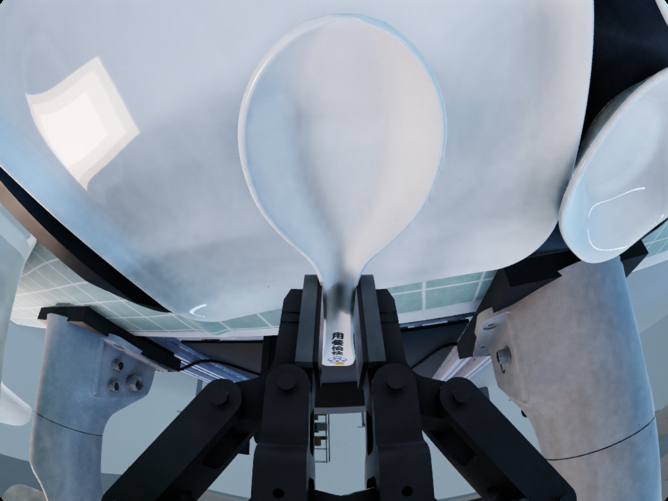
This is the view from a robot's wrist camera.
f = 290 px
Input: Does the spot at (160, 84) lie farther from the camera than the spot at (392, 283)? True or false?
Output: false
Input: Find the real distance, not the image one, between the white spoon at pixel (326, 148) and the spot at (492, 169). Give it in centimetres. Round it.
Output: 8
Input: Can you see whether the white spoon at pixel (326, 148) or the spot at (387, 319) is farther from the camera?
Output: spot at (387, 319)
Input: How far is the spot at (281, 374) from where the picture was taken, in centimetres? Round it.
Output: 7
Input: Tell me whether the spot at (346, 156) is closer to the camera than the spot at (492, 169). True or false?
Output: true
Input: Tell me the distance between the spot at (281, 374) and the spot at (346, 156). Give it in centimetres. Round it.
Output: 6
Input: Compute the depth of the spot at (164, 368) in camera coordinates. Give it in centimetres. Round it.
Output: 38
